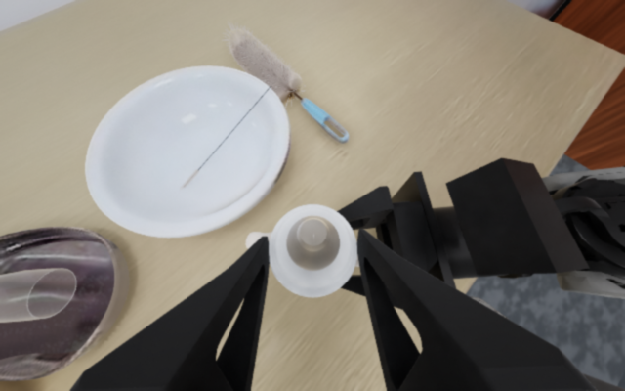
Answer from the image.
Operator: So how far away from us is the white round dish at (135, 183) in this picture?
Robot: ~21.3 centimetres
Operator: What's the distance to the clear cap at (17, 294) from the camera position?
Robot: ~16.8 centimetres
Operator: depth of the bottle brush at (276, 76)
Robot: ~26.5 centimetres
